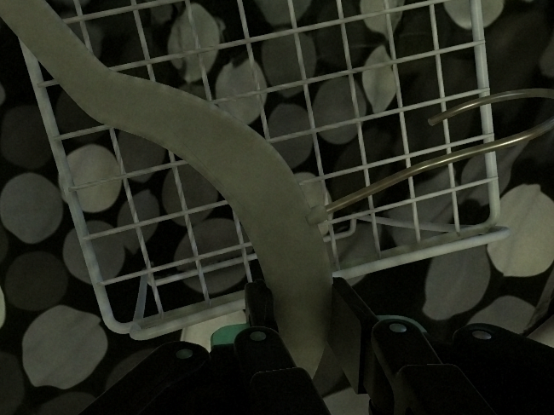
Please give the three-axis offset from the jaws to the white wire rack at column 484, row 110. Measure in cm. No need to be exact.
right 14; up 6; forward 14

